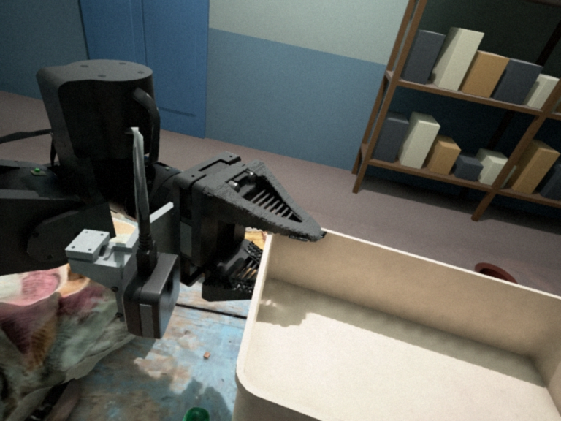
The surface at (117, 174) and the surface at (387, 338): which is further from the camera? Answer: surface at (117, 174)
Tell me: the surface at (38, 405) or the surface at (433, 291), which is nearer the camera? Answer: surface at (433, 291)
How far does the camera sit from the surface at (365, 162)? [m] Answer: 2.032
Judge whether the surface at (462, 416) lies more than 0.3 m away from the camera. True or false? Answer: False
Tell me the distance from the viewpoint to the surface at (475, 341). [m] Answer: 0.233
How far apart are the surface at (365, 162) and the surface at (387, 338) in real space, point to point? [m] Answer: 1.916
